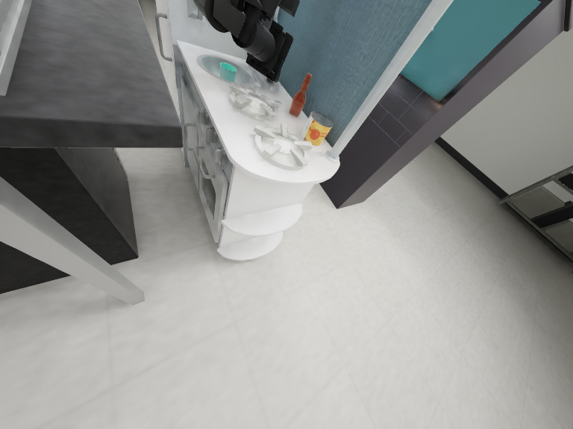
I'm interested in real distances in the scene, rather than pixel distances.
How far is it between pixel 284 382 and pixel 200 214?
683 mm

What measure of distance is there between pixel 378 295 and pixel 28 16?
1153mm

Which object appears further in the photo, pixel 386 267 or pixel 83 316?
pixel 386 267

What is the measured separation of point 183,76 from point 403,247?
55.54 inches

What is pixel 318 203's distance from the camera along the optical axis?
1.083 metres

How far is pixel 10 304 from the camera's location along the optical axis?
444 millimetres

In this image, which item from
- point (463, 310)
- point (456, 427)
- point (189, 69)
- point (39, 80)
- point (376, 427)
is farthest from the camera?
point (463, 310)

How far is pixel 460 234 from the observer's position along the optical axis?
155.4cm

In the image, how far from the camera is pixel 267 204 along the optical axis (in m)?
0.542

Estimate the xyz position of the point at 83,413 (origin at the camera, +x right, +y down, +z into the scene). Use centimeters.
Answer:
(-46.0, 45.3, 39.8)

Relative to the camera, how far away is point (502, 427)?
734 millimetres

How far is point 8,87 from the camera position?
0.114 meters

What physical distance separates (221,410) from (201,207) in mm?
675

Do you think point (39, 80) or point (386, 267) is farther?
point (386, 267)

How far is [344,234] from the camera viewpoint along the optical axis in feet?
3.346

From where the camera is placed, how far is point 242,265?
70.8 cm

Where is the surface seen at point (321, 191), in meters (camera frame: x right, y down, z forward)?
(0.229, -0.150, 1.158)
